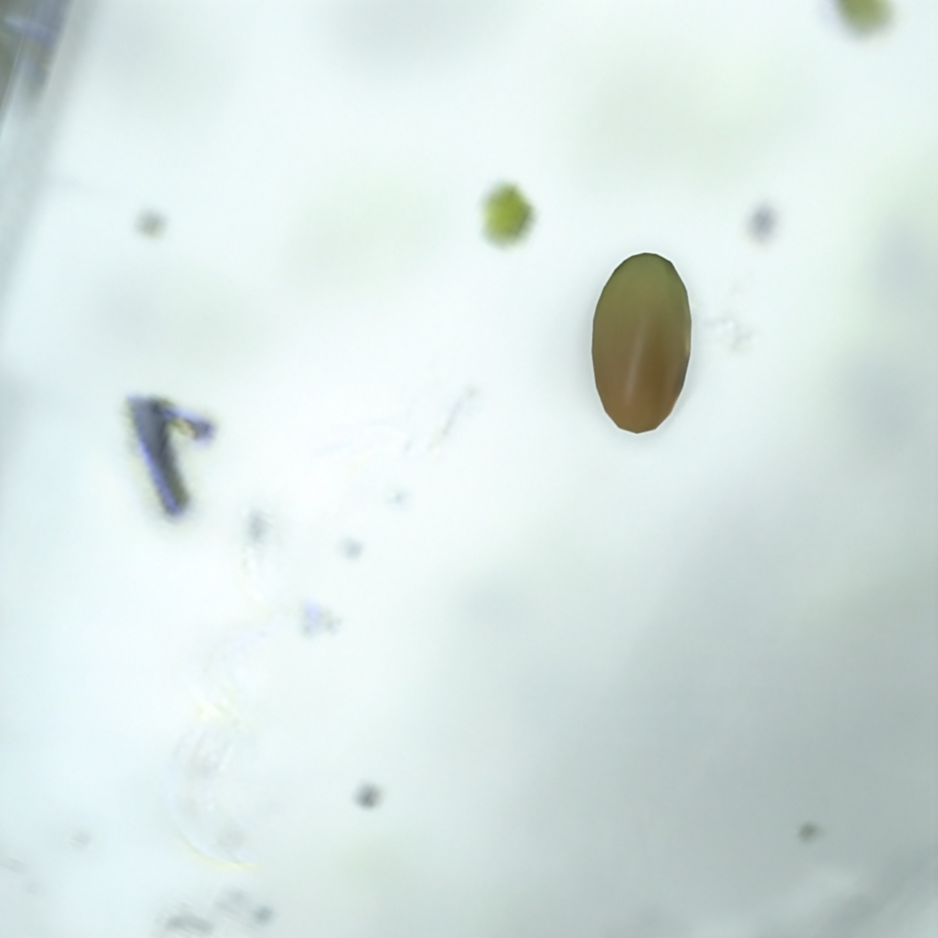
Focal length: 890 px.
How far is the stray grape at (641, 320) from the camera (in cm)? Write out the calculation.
True size: about 2.7 cm
Opposite edges: (638, 433), (644, 252)
Apparent size = sqrt((644 - 638)^2 + (433 - 252)^2) = 181 px
Depth = focal length * true size / apparent size = 890 * 2.7 / 181 = 13.3 cm
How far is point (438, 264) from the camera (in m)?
0.135
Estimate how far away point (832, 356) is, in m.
0.135
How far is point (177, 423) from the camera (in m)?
0.144
